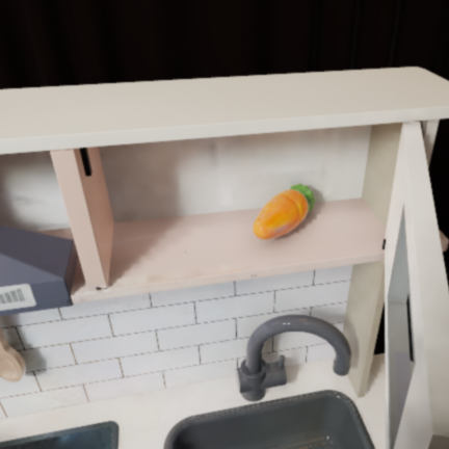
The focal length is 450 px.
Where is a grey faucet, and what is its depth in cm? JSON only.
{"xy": [257, 391], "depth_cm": 57.8}
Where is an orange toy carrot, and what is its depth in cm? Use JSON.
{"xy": [292, 202], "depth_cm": 43.1}
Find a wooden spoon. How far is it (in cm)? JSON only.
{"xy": [0, 357], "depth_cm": 48.8}
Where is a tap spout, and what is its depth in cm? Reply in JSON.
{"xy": [269, 329], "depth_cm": 52.5}
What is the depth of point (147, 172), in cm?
43.8
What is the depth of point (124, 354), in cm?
55.5
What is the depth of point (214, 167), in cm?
45.1
